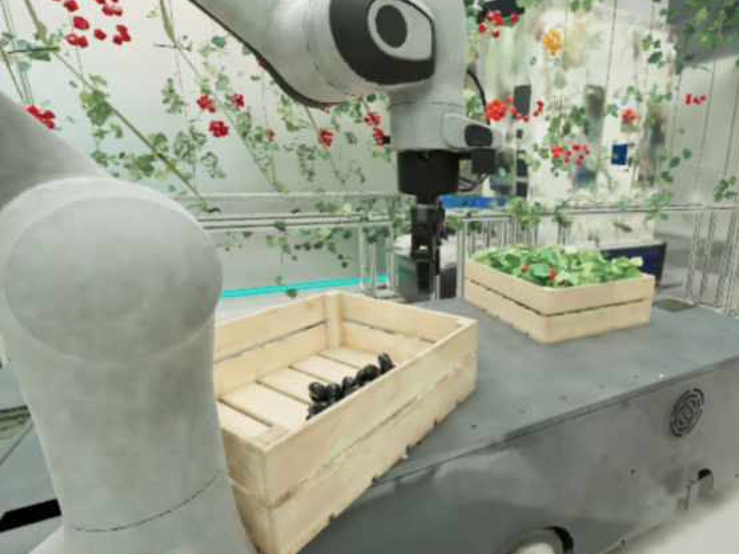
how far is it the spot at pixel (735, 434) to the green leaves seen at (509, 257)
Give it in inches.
29.6 in.

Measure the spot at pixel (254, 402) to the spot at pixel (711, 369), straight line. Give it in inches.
37.6 in.

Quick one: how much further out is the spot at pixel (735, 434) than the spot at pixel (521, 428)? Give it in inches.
8.1 in.

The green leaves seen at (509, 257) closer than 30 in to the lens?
Nope.

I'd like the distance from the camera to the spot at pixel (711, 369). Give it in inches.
28.5 in.

